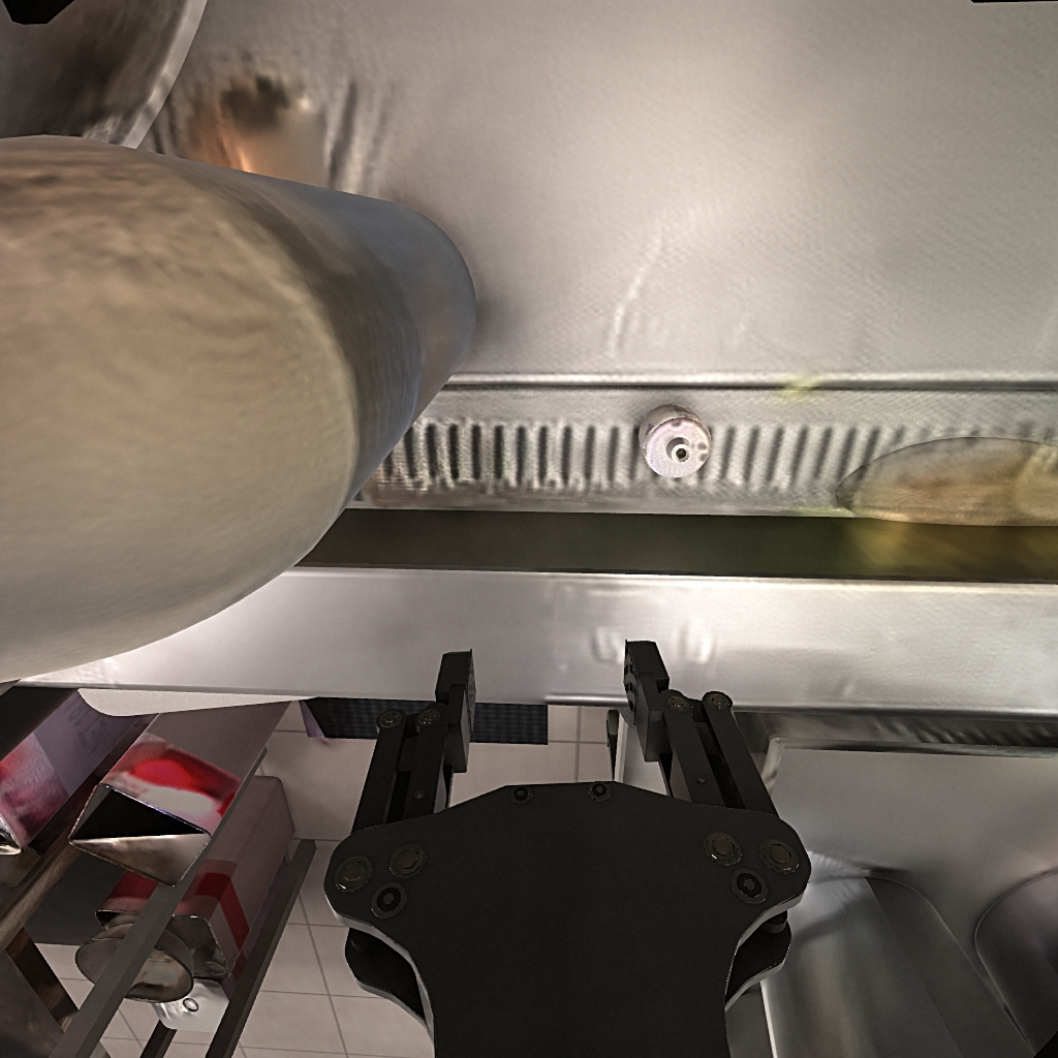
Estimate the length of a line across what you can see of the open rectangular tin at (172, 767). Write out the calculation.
Physical span ≈ 21.0 cm
Endpoints: (132, 744), (232, 802)
Apparent span = √((232 − 132)² + (802 − 744)²) = 116 px
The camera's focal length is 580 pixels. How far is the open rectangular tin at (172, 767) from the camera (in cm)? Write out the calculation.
Depth = focal length × physical span / apparent span = 580 × 21.0 / 116 = 105.0 cm
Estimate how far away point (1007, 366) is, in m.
0.28
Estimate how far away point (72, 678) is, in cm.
31.2
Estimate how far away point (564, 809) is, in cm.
11.8
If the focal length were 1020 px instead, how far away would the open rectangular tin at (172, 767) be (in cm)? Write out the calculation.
Depth = focal length × physical span / apparent span = 1020 × 21.0 / 116 = 184.7 cm
